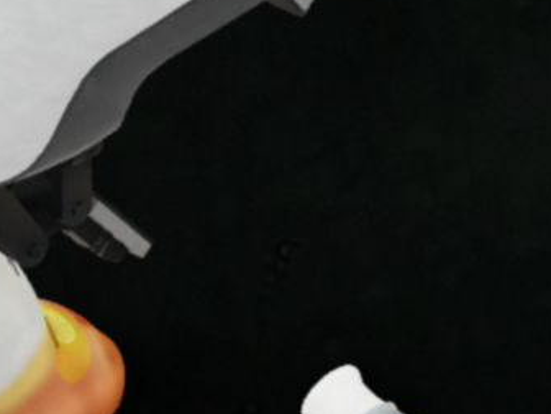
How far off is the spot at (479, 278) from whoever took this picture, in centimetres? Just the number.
111.7
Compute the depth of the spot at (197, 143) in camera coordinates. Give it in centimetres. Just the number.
118.2
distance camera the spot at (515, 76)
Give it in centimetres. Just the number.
114.7
